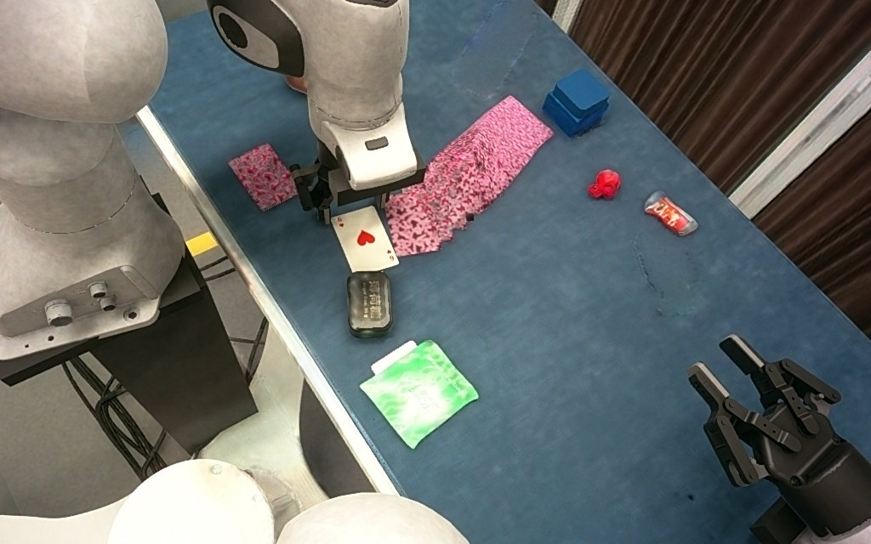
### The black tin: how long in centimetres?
7.6 centimeters

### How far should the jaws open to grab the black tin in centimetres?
4.8 centimeters

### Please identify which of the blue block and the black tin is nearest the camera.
The black tin

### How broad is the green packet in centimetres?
9.3 centimeters

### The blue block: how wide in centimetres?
8.0 centimeters

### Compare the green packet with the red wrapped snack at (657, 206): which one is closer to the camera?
The green packet

